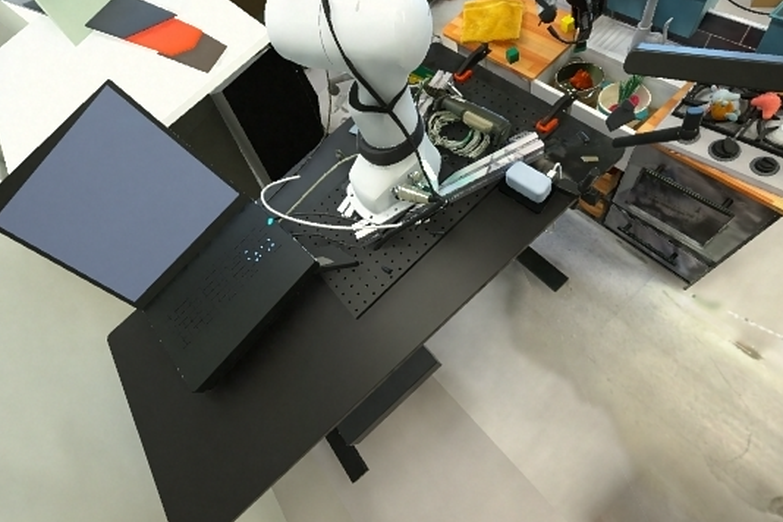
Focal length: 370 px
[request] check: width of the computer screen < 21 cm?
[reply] No.
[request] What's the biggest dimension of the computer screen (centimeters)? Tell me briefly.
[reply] It comes to about 54.7 cm.
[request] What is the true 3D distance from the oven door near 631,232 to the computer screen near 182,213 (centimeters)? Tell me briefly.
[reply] About 134.5 cm apart.
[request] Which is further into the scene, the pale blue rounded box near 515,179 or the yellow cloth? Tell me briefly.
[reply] The yellow cloth.
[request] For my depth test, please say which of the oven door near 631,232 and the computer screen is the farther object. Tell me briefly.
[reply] The oven door is further away.
